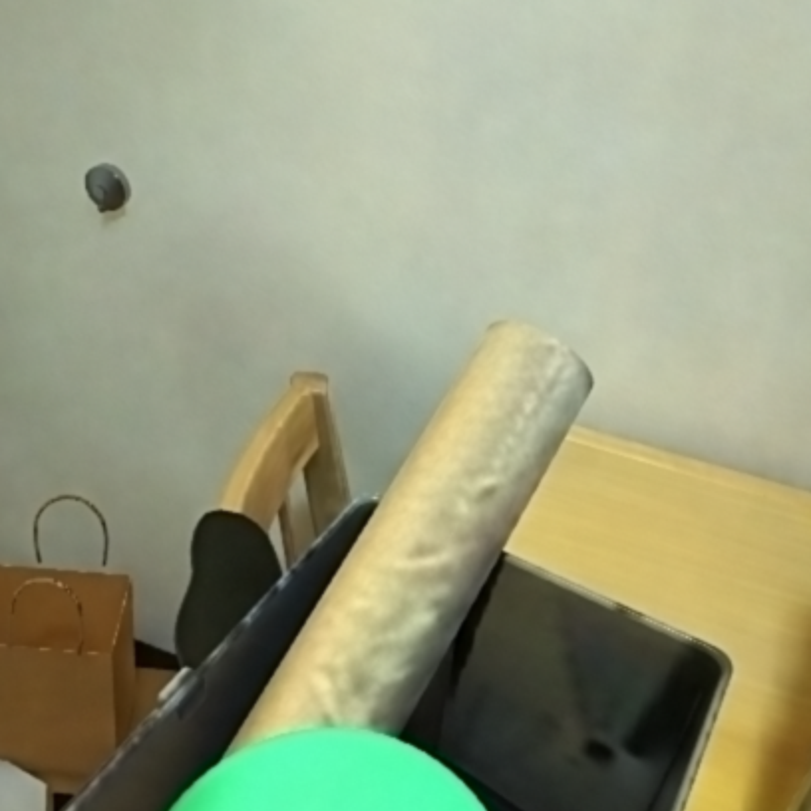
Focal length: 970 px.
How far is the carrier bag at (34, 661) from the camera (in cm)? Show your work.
Real size ≈ 25.3 cm
Edges: (26, 769), (42, 568)
Apparent size = sqrt((42 - 26)^2 + (769 - 568)^2) = 202 px
Depth = focal length * real size / apparent size = 970 * 25.3 / 202 = 121.5 cm
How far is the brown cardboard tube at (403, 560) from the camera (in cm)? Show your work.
Real size ≈ 4.3 cm
Edges: (361, 534), (472, 602)
Apparent size = sqrt((472 - 361)^2 + (602 - 534)^2) = 130 px
Depth = focal length * real size / apparent size = 970 * 4.3 / 130 = 32.1 cm
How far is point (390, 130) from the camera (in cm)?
93.0
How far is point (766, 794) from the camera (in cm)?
67.6
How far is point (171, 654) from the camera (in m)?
1.51
